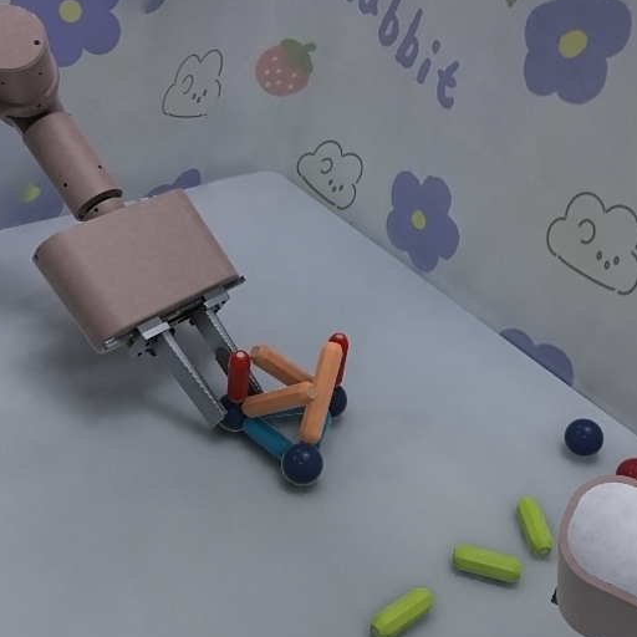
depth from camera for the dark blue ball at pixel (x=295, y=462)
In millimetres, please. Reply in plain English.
Somewhere near 659 mm.

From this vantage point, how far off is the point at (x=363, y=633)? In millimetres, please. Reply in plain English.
It's roughly 574 mm from the lens.

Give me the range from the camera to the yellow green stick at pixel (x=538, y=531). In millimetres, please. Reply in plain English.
That's 640 mm.

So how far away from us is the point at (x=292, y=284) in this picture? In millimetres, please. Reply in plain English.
Somewhere near 915 mm.

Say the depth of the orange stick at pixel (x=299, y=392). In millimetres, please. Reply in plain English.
Around 642 mm.

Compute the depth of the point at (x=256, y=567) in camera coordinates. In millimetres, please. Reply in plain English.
Its depth is about 610 mm.

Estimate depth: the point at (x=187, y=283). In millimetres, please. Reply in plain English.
714 mm, roughly.

